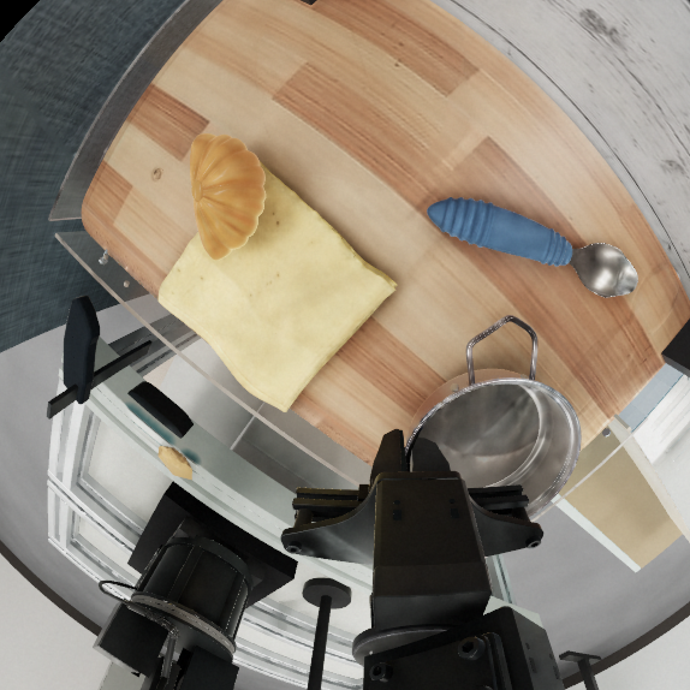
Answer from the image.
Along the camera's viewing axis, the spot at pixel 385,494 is 0.095 m out.
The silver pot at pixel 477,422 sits 0.179 m from the camera.
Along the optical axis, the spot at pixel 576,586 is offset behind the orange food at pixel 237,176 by 0.814 m.
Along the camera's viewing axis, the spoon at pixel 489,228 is 0.153 m out.
